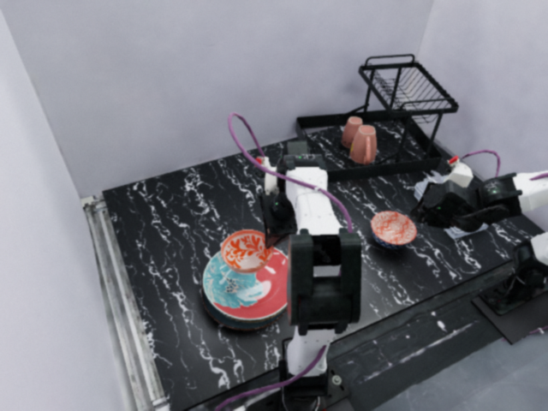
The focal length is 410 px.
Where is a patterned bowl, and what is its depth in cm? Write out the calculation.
Location: (388, 225)
Edges: (371, 230), (415, 230)
Span in the image = 415 - 371 = 44 px
True span ≈ 11.4 cm
Distance from the camera = focal length × true span / span in the image = 410 × 11.4 / 44 = 106.2 cm
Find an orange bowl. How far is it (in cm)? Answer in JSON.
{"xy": [238, 255], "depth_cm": 93.5}
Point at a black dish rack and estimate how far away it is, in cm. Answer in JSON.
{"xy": [332, 177], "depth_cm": 124.2}
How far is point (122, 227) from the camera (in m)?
1.127
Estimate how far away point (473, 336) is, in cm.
94.2
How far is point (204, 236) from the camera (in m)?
1.116
